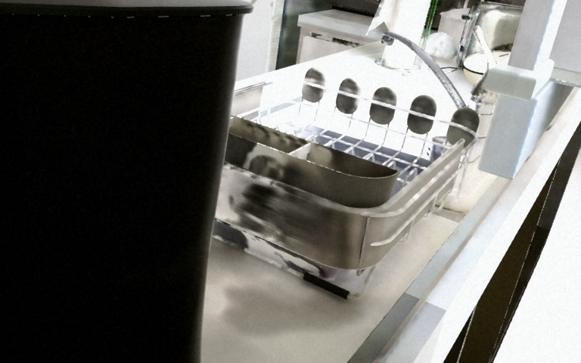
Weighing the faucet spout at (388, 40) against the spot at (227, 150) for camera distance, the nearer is the spot at (227, 150).
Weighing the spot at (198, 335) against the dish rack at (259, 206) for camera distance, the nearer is the spot at (198, 335).
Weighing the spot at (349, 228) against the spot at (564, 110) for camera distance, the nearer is the spot at (349, 228).
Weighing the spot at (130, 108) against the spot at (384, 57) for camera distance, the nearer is the spot at (130, 108).
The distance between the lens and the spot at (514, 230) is 79.7 centimeters.
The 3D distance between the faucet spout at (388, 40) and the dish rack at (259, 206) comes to 72.4 centimeters.
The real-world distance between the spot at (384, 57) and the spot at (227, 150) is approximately 111.4 centimeters.
